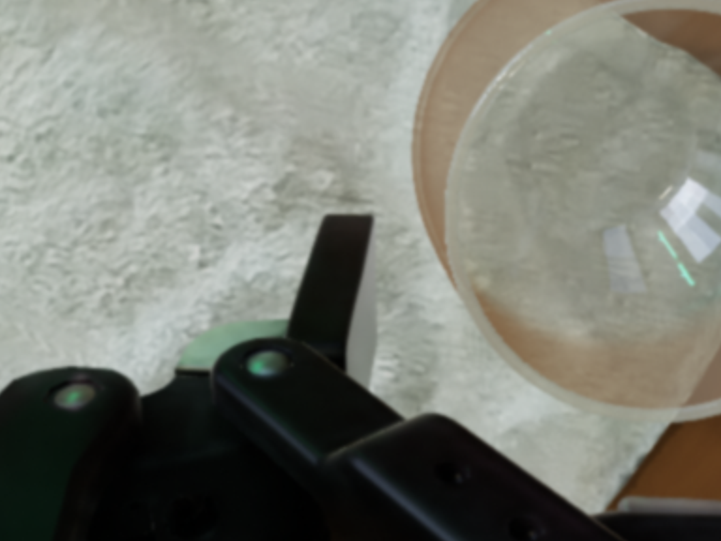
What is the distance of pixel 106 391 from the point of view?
0.111 metres

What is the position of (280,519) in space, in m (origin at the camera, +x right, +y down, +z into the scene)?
(-0.008, 0.026, 0.117)

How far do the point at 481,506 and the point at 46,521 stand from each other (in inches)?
1.44

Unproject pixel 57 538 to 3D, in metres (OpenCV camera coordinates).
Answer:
(-0.025, 0.022, 0.093)

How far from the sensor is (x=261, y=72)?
11.17 inches

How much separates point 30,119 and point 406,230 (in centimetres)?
10.0

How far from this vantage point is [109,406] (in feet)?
0.357

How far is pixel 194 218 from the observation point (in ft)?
0.968

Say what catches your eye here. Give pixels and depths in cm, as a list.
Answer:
- stemless wine glass (588, 115): 26.8 cm

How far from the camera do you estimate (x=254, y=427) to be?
0.353ft

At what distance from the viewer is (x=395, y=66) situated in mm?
280

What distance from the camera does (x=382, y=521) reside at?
92 mm

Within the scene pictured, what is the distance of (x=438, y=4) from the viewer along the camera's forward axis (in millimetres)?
272
